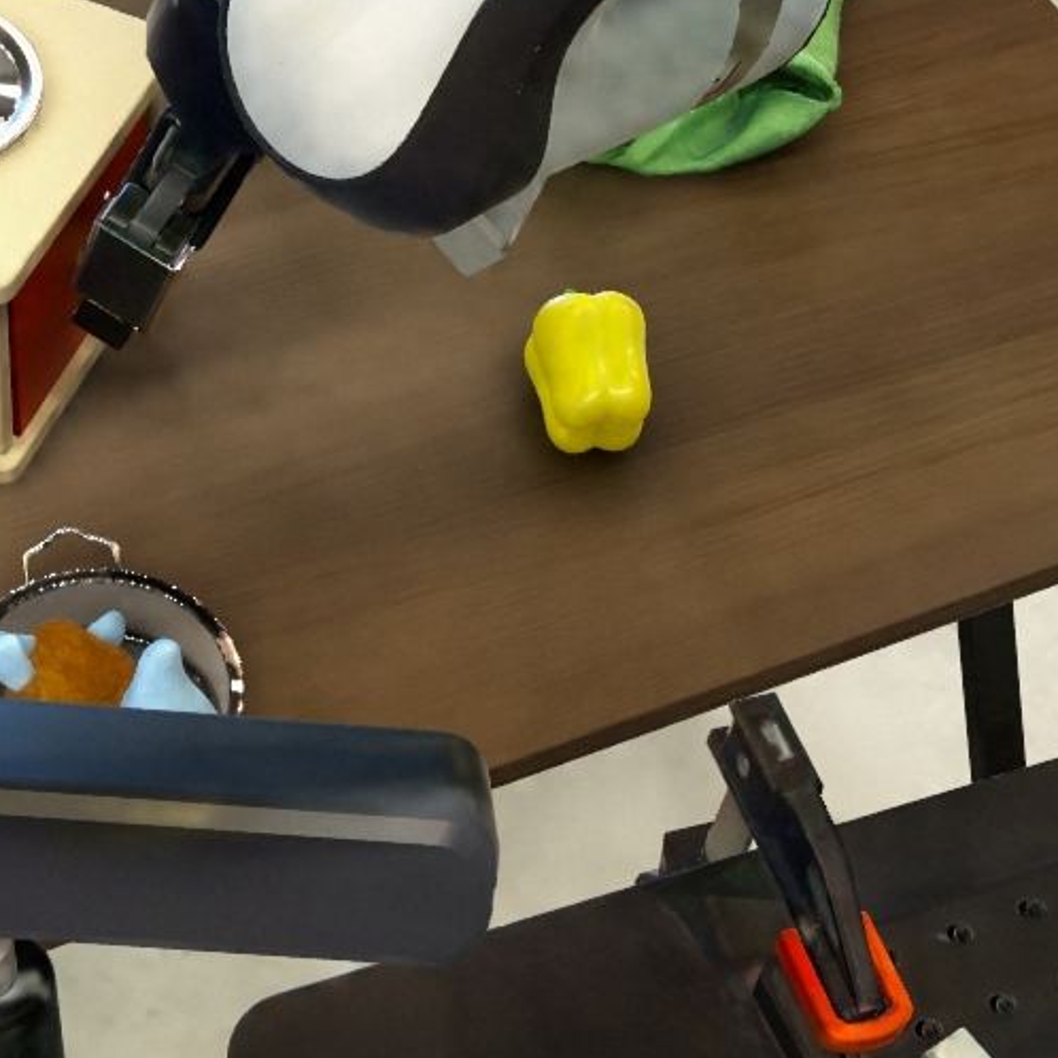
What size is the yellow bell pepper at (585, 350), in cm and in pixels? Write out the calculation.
Real span ≈ 6.0 cm
Endpoints: (583, 293), (591, 447)
Span in the image = √((591 - 583)² + (447 - 293)²) = 154 px
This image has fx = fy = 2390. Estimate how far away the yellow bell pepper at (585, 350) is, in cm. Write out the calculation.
Depth = focal length × real span / span in the image = 2390 × 6.0 / 154 = 93.1 cm
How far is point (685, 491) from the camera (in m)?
0.930
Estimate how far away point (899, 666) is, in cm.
177.2
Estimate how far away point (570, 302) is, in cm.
92.3
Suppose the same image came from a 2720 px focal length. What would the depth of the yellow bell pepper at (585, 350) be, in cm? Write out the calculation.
Depth = focal length × real span / span in the image = 2720 × 6.0 / 154 = 106.0 cm
